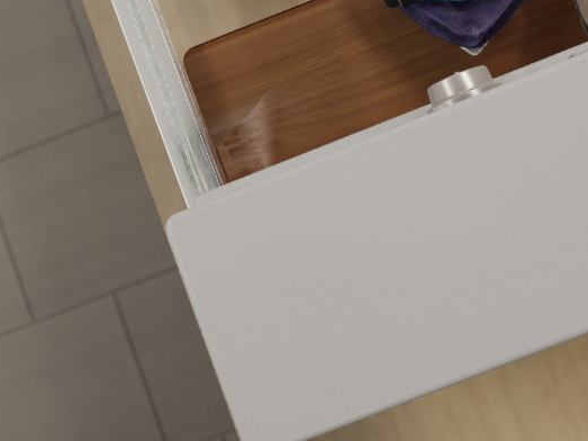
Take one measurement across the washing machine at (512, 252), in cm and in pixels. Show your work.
True span: about 14.3 cm
Endpoints: (456, 102), (549, 348)
Apparent span = sqrt((549 - 456)^2 + (348 - 102)^2) = 263 px
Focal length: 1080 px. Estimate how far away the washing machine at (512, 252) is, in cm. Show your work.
Depth = focal length * true span / apparent span = 1080 * 14.3 / 263 = 58.7 cm
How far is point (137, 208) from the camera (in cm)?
198.6
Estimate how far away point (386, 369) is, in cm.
59.3
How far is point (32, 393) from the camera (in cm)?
197.1
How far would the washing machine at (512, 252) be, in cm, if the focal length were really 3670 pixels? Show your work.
Depth = focal length * true span / apparent span = 3670 * 14.3 / 263 = 199.5 cm
